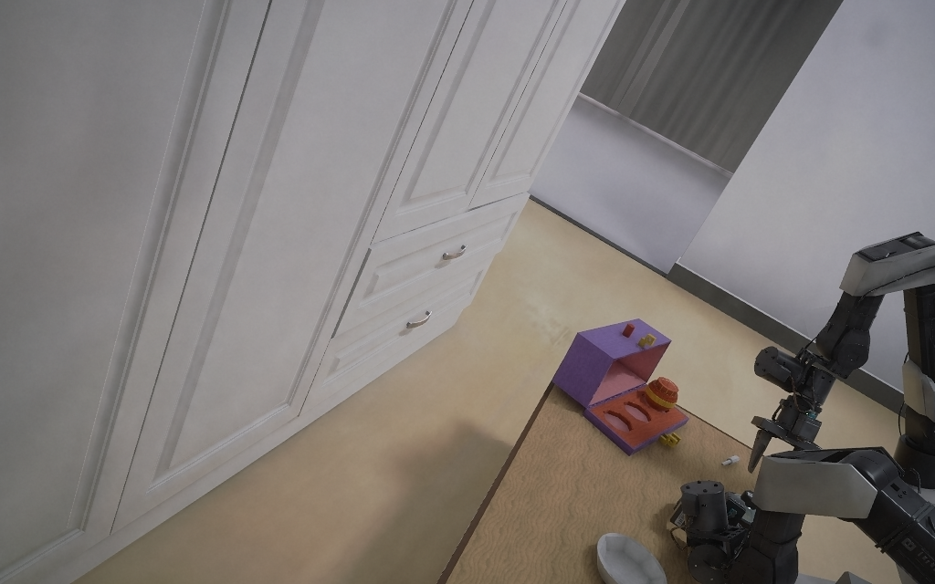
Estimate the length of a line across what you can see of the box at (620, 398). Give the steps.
Physical size ≈ 24.3 cm
Opposite edges: (604, 326), (633, 454)
Size in pixels = sqrt((633 - 604)^2 + (454 - 326)^2) = 131 px
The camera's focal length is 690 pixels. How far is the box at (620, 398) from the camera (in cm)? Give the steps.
Depth = focal length * physical size / size in pixels = 690 * 24.3 / 131 = 128.0 cm
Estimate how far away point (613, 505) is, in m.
1.06
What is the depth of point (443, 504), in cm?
134.0
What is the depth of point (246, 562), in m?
1.05
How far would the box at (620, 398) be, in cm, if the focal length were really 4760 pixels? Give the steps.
Depth = focal length * physical size / size in pixels = 4760 * 24.3 / 131 = 883.0 cm
